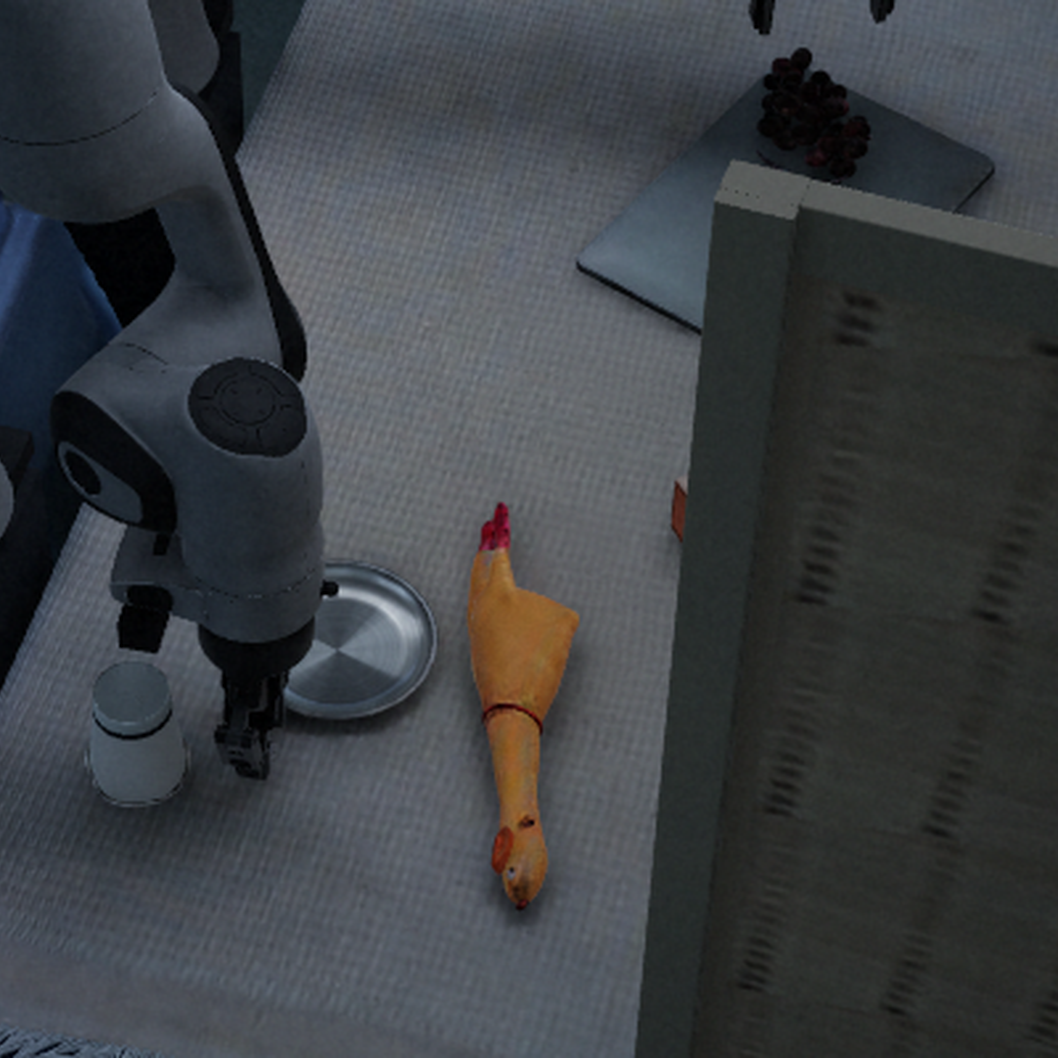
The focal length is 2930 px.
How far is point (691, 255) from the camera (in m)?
2.269
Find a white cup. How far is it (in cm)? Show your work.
Position in the image: (141, 752)
Edges: (137, 661), (137, 806)
Apparent size = 806 - 661 = 145 px
Real size: about 10.1 cm
Depth = focal length * real size / apparent size = 2930 * 10.1 / 145 = 204.1 cm
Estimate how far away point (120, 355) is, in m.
1.772
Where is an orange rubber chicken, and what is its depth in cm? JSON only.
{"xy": [501, 622], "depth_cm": 198.9}
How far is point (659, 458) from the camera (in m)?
2.154
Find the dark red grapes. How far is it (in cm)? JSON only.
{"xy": [786, 99], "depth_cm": 231.2}
